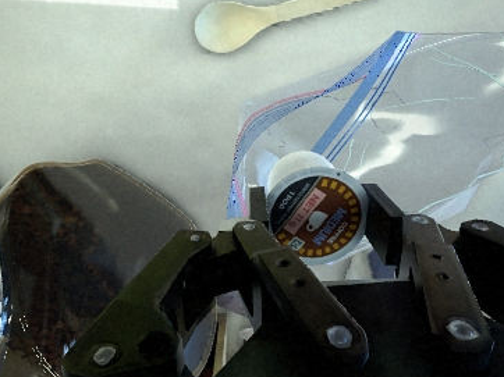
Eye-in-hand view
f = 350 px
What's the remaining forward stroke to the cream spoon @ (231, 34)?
It's 14.6 centimetres.
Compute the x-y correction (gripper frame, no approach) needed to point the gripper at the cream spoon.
Move the gripper 4.0 centimetres left and 8.0 centimetres up.
